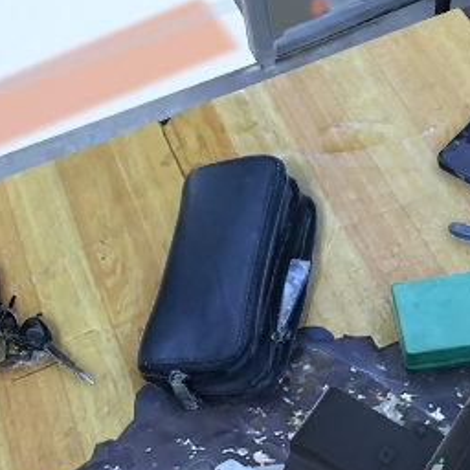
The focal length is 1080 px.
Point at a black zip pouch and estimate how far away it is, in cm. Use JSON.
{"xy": [239, 223], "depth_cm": 88.9}
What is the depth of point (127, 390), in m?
0.87
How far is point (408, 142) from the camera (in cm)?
99.0
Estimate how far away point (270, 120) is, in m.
1.03
